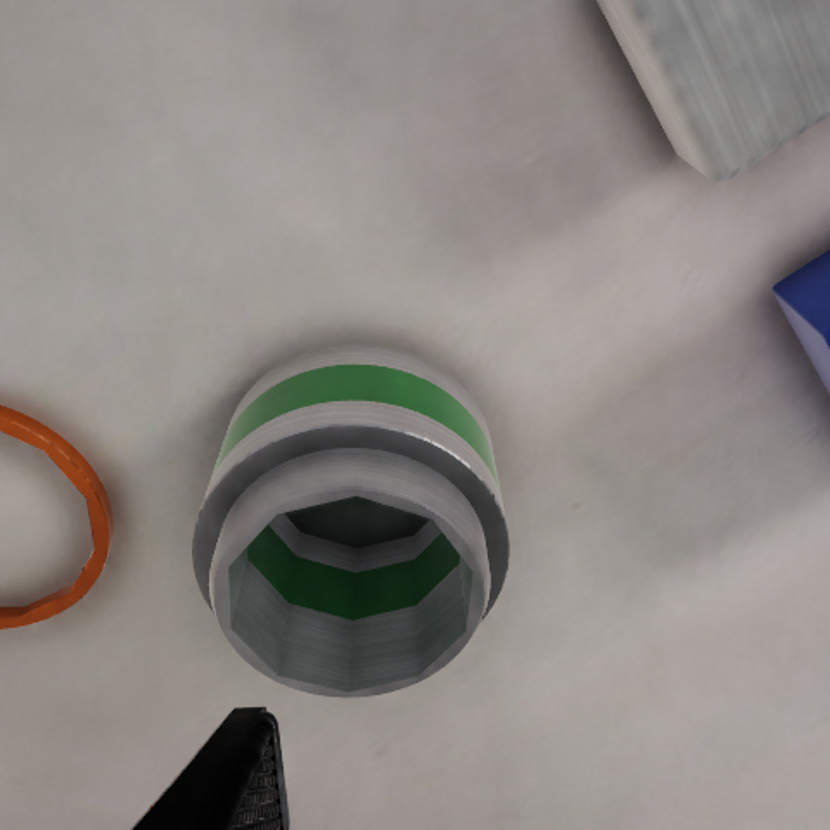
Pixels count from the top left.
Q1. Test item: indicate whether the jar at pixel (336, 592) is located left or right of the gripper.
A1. left

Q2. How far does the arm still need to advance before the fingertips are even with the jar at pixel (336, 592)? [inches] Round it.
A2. roughly 2 in

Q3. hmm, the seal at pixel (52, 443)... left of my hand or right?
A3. left

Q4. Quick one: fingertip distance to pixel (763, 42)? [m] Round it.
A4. roughly 0.10 m

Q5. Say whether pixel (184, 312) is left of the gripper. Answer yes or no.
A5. yes

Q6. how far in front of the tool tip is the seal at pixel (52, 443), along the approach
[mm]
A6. roughly 63 mm

